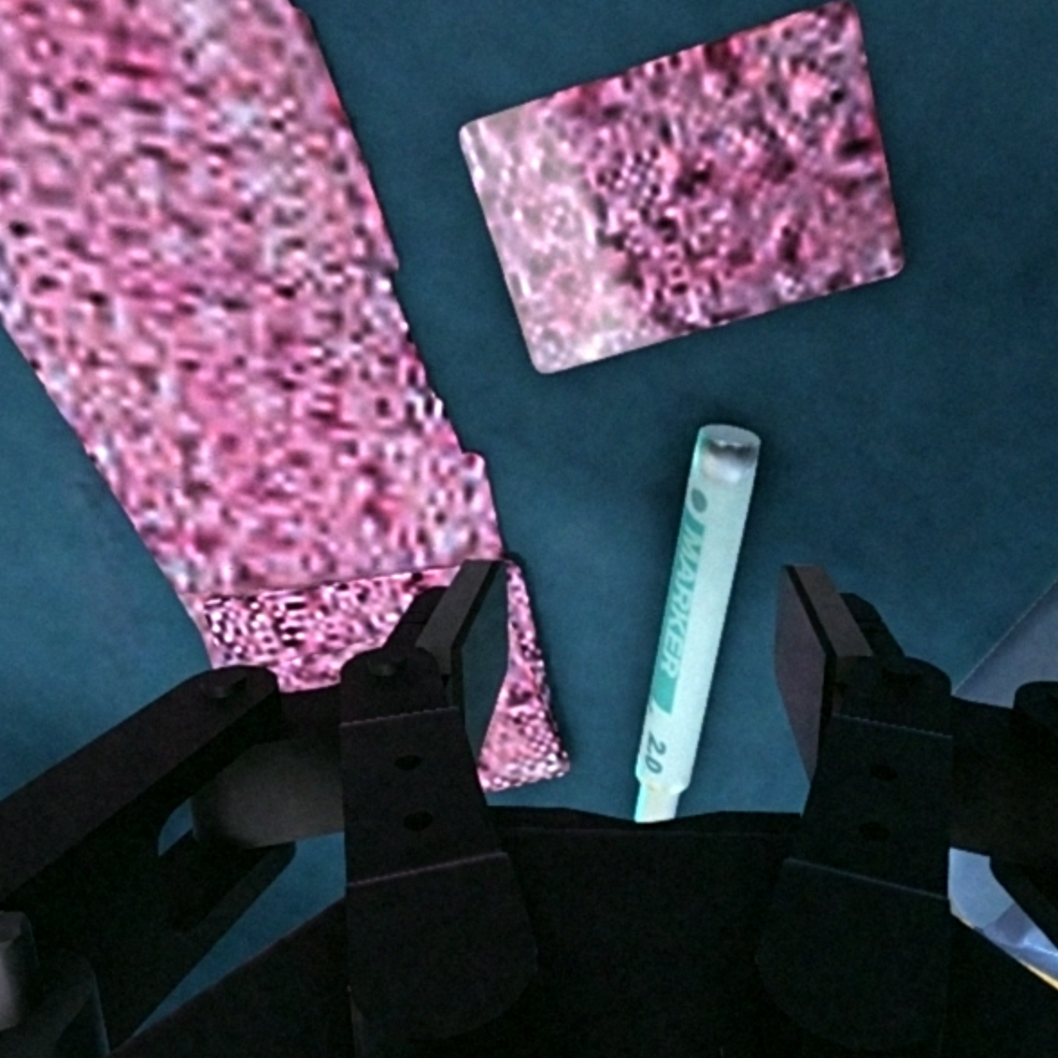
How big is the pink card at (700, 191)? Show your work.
True size: about 8.7 cm
Edge pixels: (499, 258), (879, 132)
Apparent size = sqrt((879 - 499)^2 + (258 - 132)^2) = 400 px
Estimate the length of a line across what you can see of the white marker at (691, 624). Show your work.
True size: about 1.5 cm
Edge pixels: (663, 619), (720, 631)
Apparent size = sqrt((720 - 663)^2 + (631 - 619)^2) = 58 px
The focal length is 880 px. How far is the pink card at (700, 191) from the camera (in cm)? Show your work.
Depth = focal length * true size / apparent size = 880 * 8.7 / 400 = 19.1 cm
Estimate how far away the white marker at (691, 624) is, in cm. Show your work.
Depth = focal length * true size / apparent size = 880 * 1.5 / 58 = 22.8 cm
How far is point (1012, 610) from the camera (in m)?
0.234
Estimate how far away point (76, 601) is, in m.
0.243
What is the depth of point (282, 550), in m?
0.232
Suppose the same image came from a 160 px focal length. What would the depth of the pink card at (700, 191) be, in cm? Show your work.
Depth = focal length * true size / apparent size = 160 * 8.7 / 400 = 3.5 cm
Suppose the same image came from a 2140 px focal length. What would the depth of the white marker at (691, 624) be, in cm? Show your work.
Depth = focal length * true size / apparent size = 2140 * 1.5 / 58 = 55.3 cm
